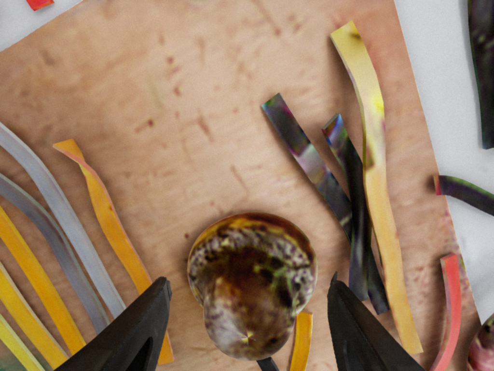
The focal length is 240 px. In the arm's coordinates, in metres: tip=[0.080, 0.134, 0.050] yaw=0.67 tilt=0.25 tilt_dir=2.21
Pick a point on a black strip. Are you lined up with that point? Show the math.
Black strip: pixel (327, 191)
Going straight down, the gripper lands at: (250, 251)
Error right in the picture ~ 0.034 m
Error up in the picture ~ 0.036 m
Picture right, in the arm's axes = (cos(yaw), sin(yaw)) = (cos(0.67), sin(0.67)) = (0.784, 0.621)
Picture up, in the arm's axes = (-sin(yaw), cos(yaw)) = (-0.621, 0.784)
Move = error right * picture right + error up * picture up = 0.034 * (0.784, 0.621) + 0.036 * (-0.621, 0.784) = (0.004, 0.049) m
Goal = tip + move = (0.080, 0.134) + (0.004, 0.049) = (0.084, 0.183) m
Length of the move = sqrt(0.004**2 + 0.049**2) = 0.049 m
Lined up (within 0.02 m)? 0.049 >= 0.02, so no
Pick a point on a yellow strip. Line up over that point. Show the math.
Yellow strip: pixel (49, 349)
Going straight down, the gripper lands at: (250, 251)
Error right in the picture ~ -0.116 m
Error up in the picture ~ -0.068 m
Picture right, in the arm's axes = (cos(yaw), sin(yaw)) = (cos(0.67), sin(0.67)) = (0.784, 0.621)
Picture up, in the arm's axes = (-sin(yaw), cos(yaw)) = (-0.621, 0.784)
Move = error right * picture right + error up * picture up = -0.116 * (0.784, 0.621) + (-0.068) * (-0.621, 0.784) = (-0.049, -0.125) m
Goal = tip + move = (0.080, 0.134) + (-0.049, -0.125) = (0.031, 0.009) m
Length of the move = sqrt((-0.049)**2 + (-0.125)**2) = 0.134 m
Lined up already (within 0.02 m)? 0.134 >= 0.02, so no
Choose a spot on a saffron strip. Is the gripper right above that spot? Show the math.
Saffron strip: pixel (46, 284)
Going straight down, the gripper lands at: (250, 251)
Error right in the picture ~ -0.110 m
Error up in the picture ~ -0.023 m
Picture right, in the arm's axes = (cos(yaw), sin(yaw)) = (cos(0.67), sin(0.67)) = (0.784, 0.621)
Picture up, in the arm's axes = (-sin(yaw), cos(yaw)) = (-0.621, 0.784)
Move = error right * picture right + error up * picture up = -0.110 * (0.784, 0.621) + (-0.023) * (-0.621, 0.784) = (-0.072, -0.086) m
Goal = tip + move = (0.080, 0.134) + (-0.072, -0.086) = (0.008, 0.048) m
Length of the move = sqrt((-0.072)**2 + (-0.086)**2) = 0.112 m
Lined up (within 0.02 m)? 0.112 >= 0.02, so no
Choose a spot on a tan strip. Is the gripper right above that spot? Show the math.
Tan strip: pixel (391, 265)
Going straight down, the gripper lands at: (250, 251)
Error right in the picture ~ 0.064 m
Error up in the picture ~ 0.003 m
Picture right, in the arm's axes = (cos(yaw), sin(yaw)) = (cos(0.67), sin(0.67)) = (0.784, 0.621)
Picture up, in the arm's axes = (-sin(yaw), cos(yaw)) = (-0.621, 0.784)
Move = error right * picture right + error up * picture up = 0.064 * (0.784, 0.621) + 0.003 * (-0.621, 0.784) = (0.048, 0.042) m
Goal = tip + move = (0.080, 0.134) + (0.048, 0.042) = (0.128, 0.176) m
Length of the move = sqrt(0.048**2 + 0.042**2) = 0.064 m
Lined up (within 0.02 m)? 0.064 >= 0.02, so no
